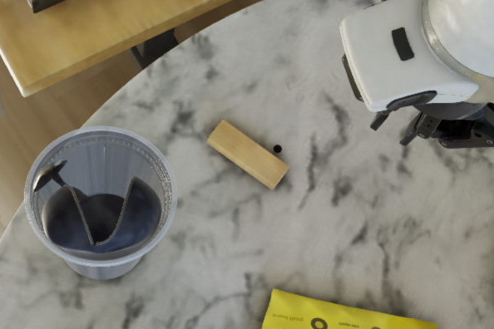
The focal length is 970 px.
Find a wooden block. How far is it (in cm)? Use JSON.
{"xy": [266, 162], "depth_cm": 89.2}
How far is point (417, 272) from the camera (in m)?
0.89
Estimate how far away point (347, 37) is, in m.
0.62
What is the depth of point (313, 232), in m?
0.89
